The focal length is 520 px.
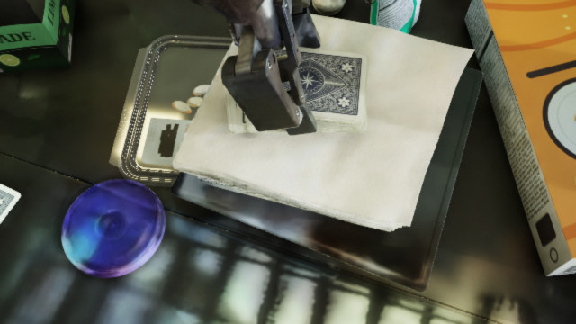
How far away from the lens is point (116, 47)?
56.6 cm

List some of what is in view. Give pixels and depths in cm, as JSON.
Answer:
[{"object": "blue disc", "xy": [95, 239], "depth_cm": 46.0}]

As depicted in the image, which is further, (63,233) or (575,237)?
(63,233)

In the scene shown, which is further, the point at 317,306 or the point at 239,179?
the point at 317,306

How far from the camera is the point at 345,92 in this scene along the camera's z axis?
0.388 metres

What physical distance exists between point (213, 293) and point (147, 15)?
0.326 metres

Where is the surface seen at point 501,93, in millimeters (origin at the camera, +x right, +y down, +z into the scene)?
(200, -64, 488)

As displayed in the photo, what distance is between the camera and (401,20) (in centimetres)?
52.4

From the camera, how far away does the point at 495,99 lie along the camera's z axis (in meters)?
0.503

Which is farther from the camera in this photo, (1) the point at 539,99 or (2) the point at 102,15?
(2) the point at 102,15

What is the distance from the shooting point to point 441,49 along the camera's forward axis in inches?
17.21

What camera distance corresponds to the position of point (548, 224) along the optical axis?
1.382ft

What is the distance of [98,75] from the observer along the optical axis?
1.803 feet

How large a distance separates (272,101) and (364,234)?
169 mm

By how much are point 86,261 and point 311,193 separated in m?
0.214

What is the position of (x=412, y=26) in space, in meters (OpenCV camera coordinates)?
(0.135, -0.146, 0.564)

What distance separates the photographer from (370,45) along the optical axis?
44.1 cm

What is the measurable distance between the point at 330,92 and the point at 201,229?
17.5 centimetres
